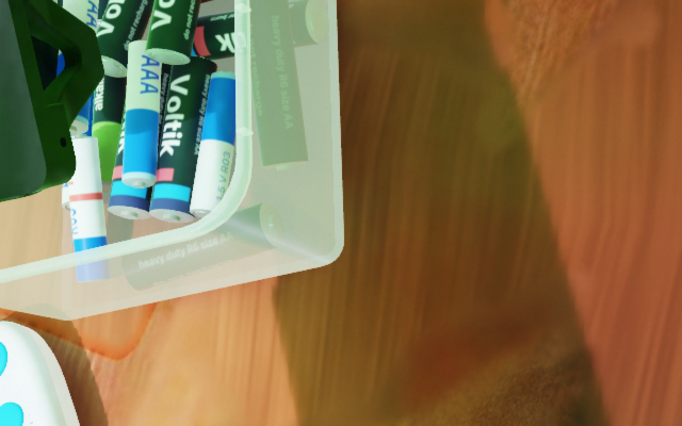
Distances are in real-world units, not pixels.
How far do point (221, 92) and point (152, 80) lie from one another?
0.071 ft

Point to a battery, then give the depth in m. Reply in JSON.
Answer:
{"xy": [191, 98], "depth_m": 0.611}

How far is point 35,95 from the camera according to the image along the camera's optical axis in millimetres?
471

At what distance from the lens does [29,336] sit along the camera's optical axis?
616 millimetres

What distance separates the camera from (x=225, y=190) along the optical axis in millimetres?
604

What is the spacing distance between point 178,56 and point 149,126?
2.3cm

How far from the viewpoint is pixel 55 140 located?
47.5 cm

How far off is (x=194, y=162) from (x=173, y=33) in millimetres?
39

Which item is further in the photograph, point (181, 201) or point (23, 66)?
point (181, 201)

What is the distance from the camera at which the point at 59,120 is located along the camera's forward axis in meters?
0.48

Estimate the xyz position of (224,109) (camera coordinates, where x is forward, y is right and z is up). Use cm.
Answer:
(60.7, -3.5, 3.1)

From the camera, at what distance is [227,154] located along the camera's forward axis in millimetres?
606

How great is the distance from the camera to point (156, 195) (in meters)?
0.60

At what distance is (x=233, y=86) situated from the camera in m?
0.61

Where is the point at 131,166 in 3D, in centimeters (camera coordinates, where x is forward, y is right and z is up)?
(60.5, -6.3, 1.4)

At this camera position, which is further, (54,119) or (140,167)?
(140,167)

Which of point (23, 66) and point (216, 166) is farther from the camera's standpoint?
point (216, 166)
